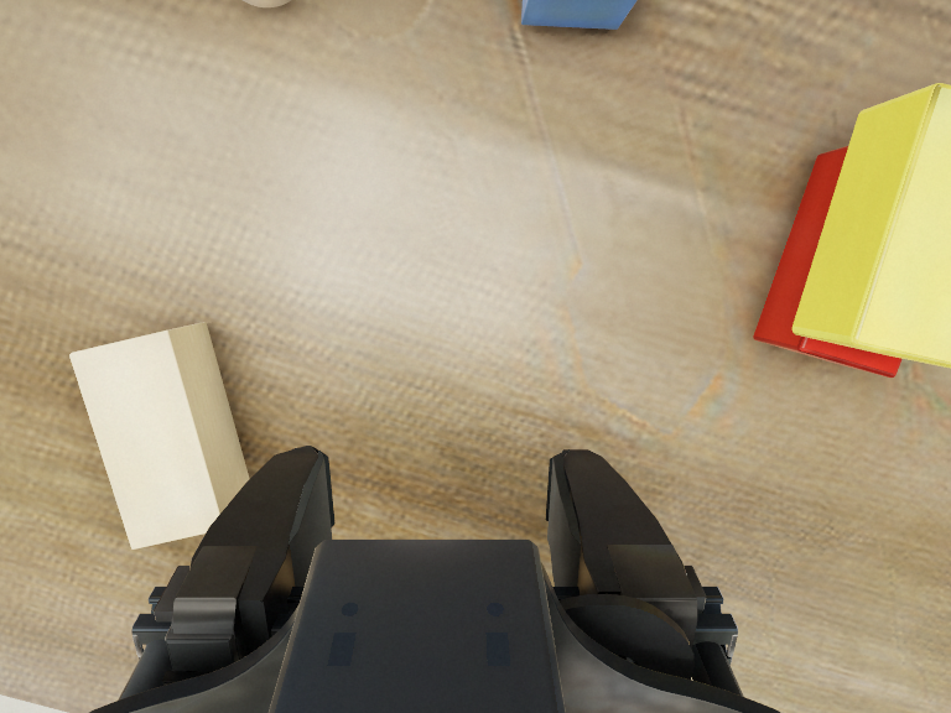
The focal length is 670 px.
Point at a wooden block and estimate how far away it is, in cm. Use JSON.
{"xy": [139, 406], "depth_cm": 19.0}
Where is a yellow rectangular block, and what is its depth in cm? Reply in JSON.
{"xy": [944, 217], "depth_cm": 15.2}
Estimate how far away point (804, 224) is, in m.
0.202
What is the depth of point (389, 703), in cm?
6.3
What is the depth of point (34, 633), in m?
0.232
